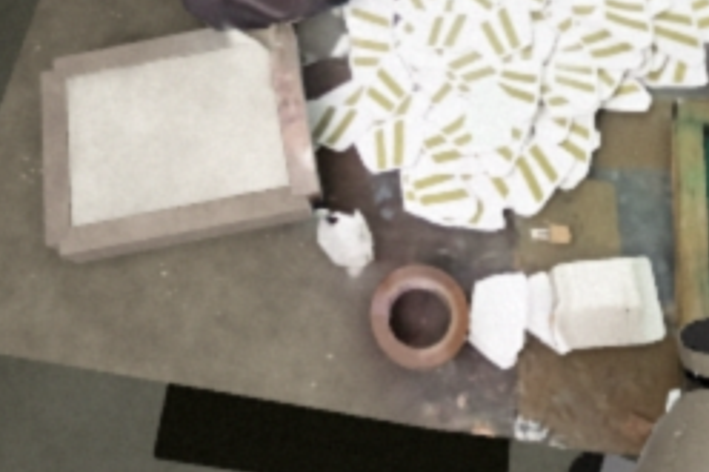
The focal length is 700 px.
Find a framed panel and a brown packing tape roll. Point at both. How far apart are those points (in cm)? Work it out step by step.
Framed panel: pixel (235, 127), depth ≈ 93.6 cm
Brown packing tape roll: pixel (444, 284), depth ≈ 84.2 cm
Gap across the image ≈ 33.1 cm
Depth gap = 93.6 - 84.2 = 9.4 cm
Distance = √(gap across the image² + depth gap²) = √(33.1² + 9.4²) = 34.4 cm
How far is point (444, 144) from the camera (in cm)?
93.5
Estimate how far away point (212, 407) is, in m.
1.214
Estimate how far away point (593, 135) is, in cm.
92.7
